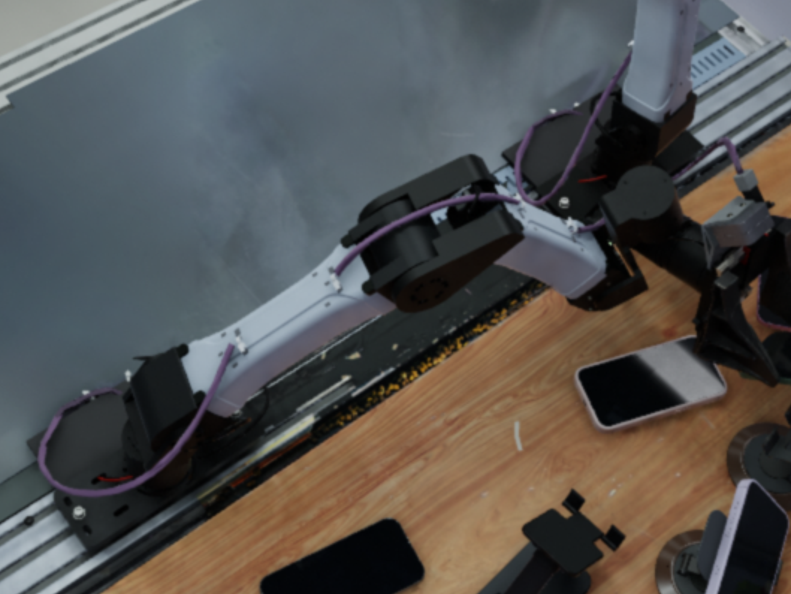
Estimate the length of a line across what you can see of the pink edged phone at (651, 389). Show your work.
Actual span ≈ 7.7 cm
Opposite edges: (639, 350), (660, 418)
Apparent span = √((660 − 639)² + (418 − 350)²) = 71 px
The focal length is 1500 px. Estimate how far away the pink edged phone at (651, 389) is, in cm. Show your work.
Depth = focal length × actual span ÷ apparent span = 1500 × 7.7 ÷ 71 = 162.7 cm
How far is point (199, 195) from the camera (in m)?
1.66
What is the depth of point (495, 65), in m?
1.81
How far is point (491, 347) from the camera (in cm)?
156.4
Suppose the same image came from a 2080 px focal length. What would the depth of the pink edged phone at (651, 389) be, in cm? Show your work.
Depth = focal length × actual span ÷ apparent span = 2080 × 7.7 ÷ 71 = 225.6 cm
